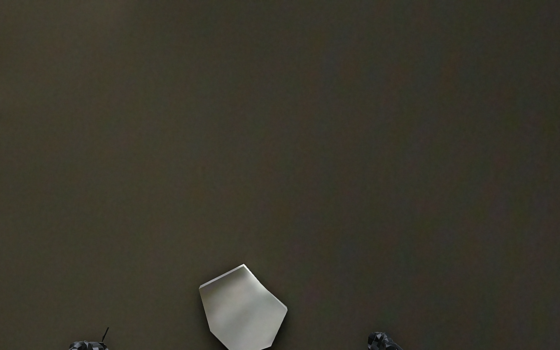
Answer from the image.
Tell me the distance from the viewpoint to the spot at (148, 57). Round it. The camera is 11 cm from the spot at (148, 57).
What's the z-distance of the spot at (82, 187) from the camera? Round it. About 12 cm.
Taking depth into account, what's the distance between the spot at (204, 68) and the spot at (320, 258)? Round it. It's about 5 cm.
